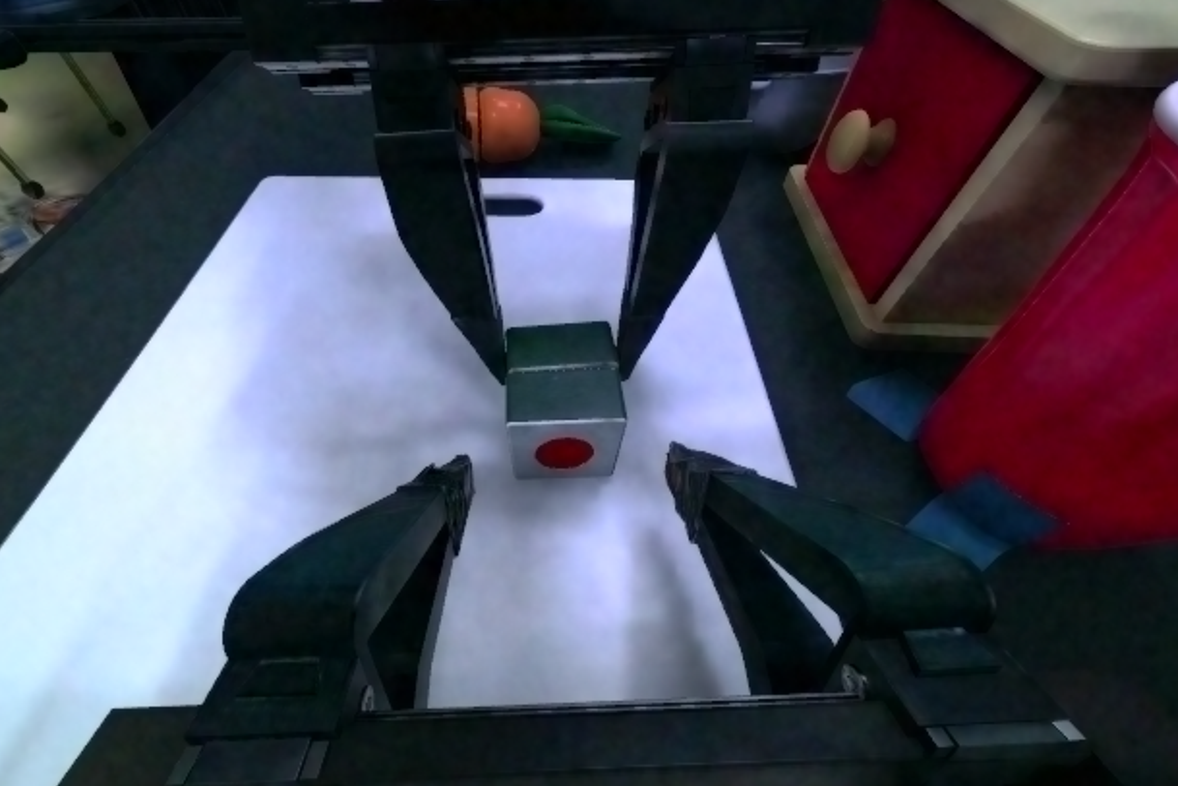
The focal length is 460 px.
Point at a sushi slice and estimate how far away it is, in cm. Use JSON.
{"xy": [567, 417], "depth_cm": 13.7}
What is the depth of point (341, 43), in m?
0.109
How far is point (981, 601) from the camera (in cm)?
6.7
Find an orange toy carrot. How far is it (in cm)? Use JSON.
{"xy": [511, 120], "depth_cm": 28.0}
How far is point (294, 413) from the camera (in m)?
0.185
